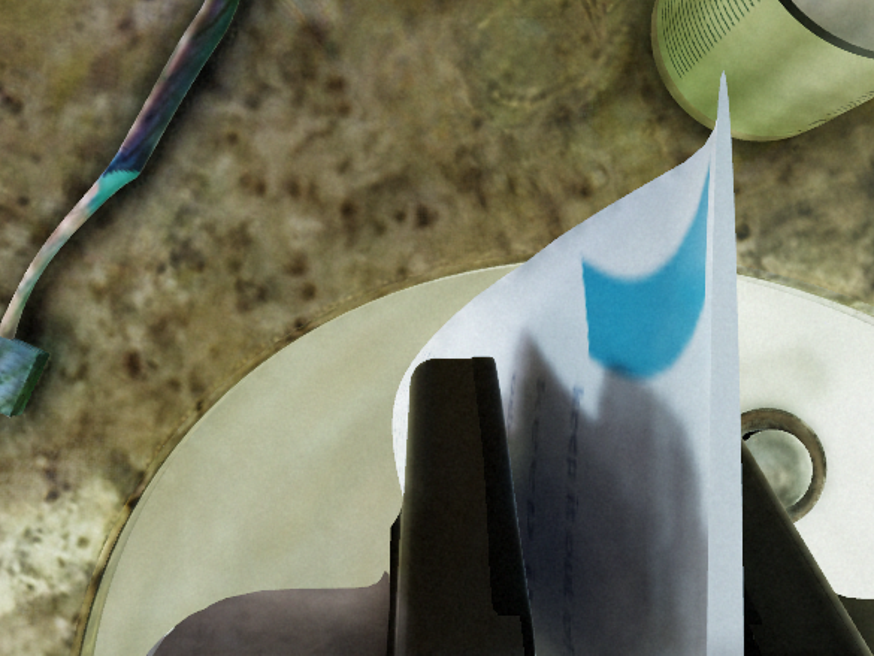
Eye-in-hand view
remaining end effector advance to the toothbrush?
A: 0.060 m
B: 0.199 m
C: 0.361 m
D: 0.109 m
B: 0.199 m
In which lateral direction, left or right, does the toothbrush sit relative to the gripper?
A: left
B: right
A: left
